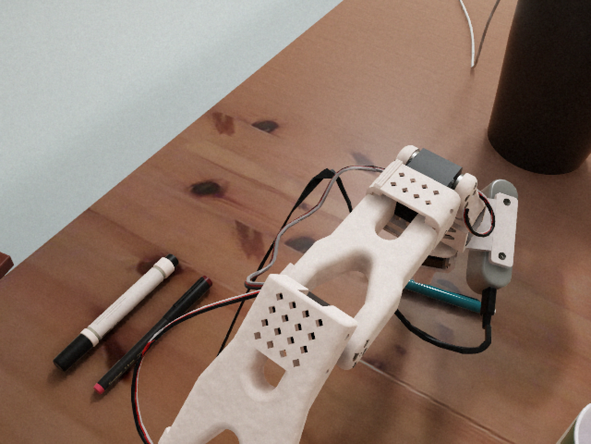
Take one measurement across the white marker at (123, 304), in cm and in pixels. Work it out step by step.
Real size: about 10.8 cm
Endpoints: (88, 338), (175, 256)
Apparent size = sqrt((175 - 88)^2 + (338 - 256)^2) = 120 px
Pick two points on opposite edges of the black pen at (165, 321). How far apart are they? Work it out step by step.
Real size: about 13.7 cm
Endpoints: (96, 392), (209, 278)
Apparent size = sqrt((209 - 96)^2 + (392 - 278)^2) = 161 px
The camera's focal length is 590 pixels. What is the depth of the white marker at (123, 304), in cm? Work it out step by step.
Depth = focal length * real size / apparent size = 590 * 10.8 / 120 = 53.1 cm
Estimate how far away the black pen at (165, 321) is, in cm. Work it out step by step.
Depth = focal length * real size / apparent size = 590 * 13.7 / 161 = 50.2 cm
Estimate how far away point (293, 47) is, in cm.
84.6
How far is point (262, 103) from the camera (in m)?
0.76
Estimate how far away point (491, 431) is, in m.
0.49
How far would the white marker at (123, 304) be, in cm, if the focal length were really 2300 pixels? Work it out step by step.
Depth = focal length * real size / apparent size = 2300 * 10.8 / 120 = 207.0 cm
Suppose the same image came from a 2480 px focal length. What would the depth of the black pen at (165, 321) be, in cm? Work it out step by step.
Depth = focal length * real size / apparent size = 2480 * 13.7 / 161 = 211.0 cm
